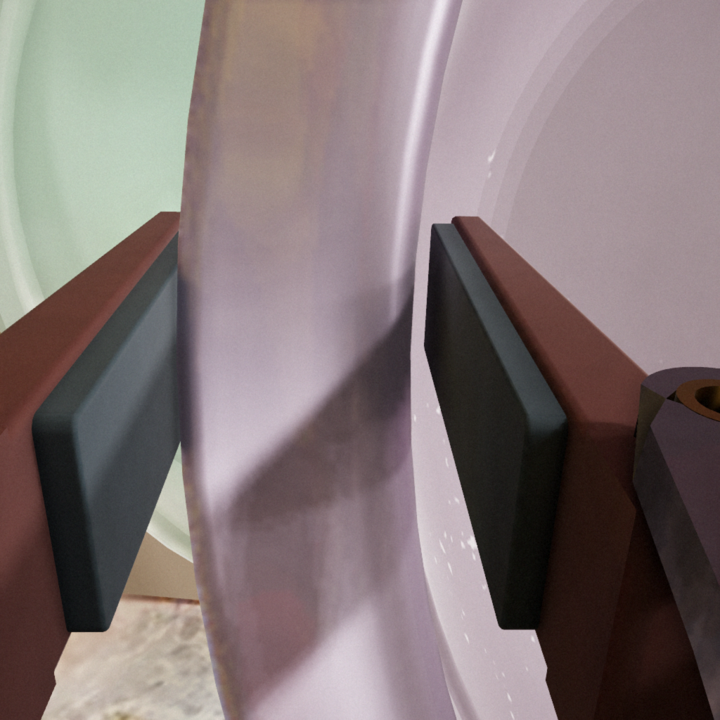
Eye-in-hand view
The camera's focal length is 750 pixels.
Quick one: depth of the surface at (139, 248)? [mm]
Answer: 87
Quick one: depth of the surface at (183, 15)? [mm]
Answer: 248
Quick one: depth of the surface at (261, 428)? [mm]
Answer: 84
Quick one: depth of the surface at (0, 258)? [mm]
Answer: 182
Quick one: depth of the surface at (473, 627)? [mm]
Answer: 188
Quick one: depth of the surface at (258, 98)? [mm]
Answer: 79
